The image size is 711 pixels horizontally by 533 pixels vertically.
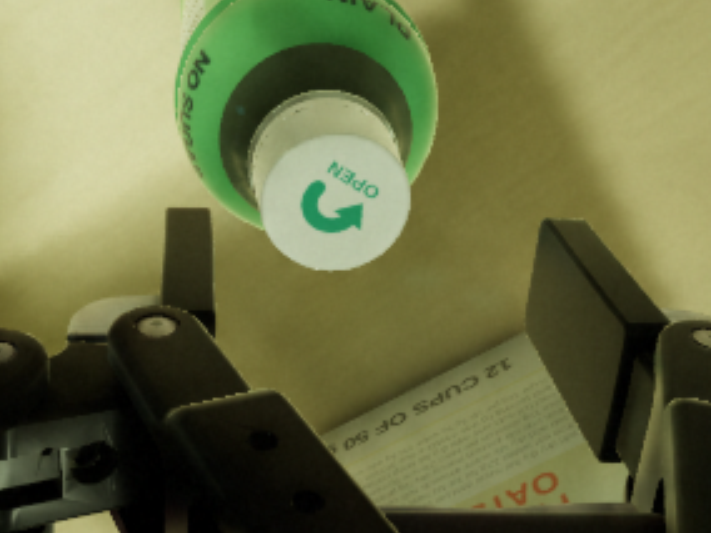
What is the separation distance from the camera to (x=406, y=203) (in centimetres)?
20.1

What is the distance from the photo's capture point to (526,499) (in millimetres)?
384

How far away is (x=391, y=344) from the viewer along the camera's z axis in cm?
46.1

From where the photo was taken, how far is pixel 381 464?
0.439 m

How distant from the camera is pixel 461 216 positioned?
437mm

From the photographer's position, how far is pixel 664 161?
0.439 metres

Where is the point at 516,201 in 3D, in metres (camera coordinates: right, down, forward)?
(0.067, -0.028, 0.438)

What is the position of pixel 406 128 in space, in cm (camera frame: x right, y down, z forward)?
(1.1, -3.2, 23.4)

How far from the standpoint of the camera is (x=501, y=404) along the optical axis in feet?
1.420

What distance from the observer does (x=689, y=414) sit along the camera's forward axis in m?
0.108

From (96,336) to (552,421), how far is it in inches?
12.05

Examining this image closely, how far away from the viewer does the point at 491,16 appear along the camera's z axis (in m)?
0.400

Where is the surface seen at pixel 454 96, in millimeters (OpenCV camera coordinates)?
(39, -69, 413)
